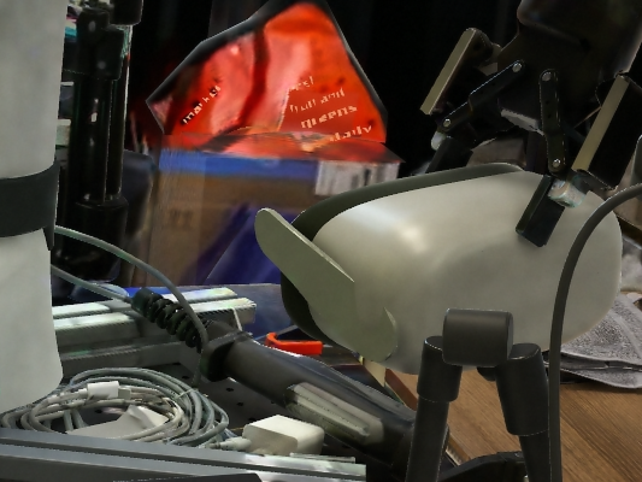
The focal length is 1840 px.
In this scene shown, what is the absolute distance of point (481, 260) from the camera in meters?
1.028

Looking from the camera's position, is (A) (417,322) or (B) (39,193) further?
(B) (39,193)

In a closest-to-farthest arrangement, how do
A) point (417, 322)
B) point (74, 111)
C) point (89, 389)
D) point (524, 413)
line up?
point (524, 413) < point (417, 322) < point (89, 389) < point (74, 111)

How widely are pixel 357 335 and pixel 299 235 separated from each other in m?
0.070

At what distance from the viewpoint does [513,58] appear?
1.095 meters

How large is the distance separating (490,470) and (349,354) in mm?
285

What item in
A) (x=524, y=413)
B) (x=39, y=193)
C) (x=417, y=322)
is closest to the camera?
(x=524, y=413)

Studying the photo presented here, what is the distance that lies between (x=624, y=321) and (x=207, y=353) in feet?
1.723

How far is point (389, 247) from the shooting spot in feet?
3.340

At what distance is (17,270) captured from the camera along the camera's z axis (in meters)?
1.089

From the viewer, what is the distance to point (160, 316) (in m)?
1.277

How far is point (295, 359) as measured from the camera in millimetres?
1222

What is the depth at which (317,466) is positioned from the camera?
1.095 metres

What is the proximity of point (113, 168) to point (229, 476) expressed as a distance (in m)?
0.454

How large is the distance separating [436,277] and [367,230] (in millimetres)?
51

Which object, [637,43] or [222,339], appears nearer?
[637,43]

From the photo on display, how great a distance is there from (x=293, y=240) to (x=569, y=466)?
39.8cm

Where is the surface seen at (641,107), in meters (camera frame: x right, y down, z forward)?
(0.180, -0.075, 1.031)

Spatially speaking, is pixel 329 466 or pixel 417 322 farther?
pixel 329 466

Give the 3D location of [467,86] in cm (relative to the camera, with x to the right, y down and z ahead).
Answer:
(9.0, -9.5, 112.7)

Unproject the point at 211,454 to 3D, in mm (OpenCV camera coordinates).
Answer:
(-65, 128, 1096)

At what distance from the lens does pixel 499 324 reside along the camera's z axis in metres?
0.886

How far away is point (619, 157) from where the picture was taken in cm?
103.0
